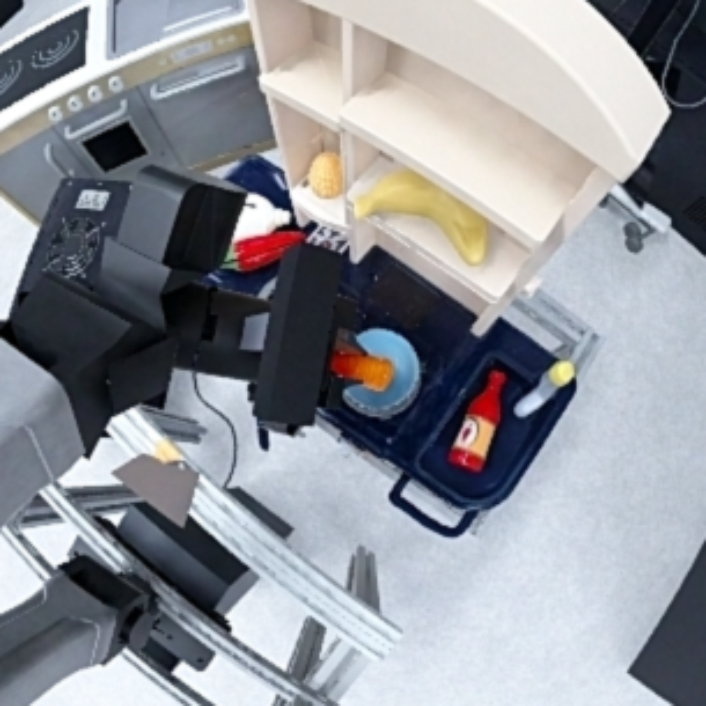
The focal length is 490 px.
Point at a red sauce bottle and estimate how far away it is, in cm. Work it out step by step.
Location: (487, 415)
Endpoints: (463, 467), (501, 373)
Size in pixels = √((501 − 463)² + (467 − 373)²) = 101 px
Physical size ≈ 10.1 cm
Depth = focal length × physical size / size in pixels = 490 × 10.1 / 101 = 49.0 cm
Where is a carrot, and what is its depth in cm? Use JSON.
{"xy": [364, 371], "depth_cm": 40.7}
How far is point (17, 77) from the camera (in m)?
0.565
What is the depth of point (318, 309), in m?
0.237
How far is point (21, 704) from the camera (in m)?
0.182
